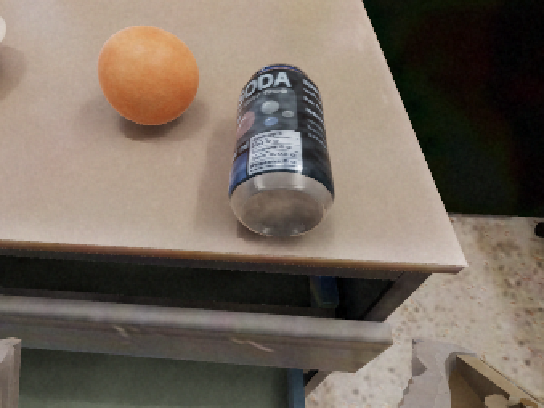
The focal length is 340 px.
the orange fruit left-right relation to gripper - left
gap fingertips the soda can - 4.4 inches
the surface at [135, 71] offset left or right of the fingertips - left 2.7 inches
the surface at [121, 79] left or right of hand - left
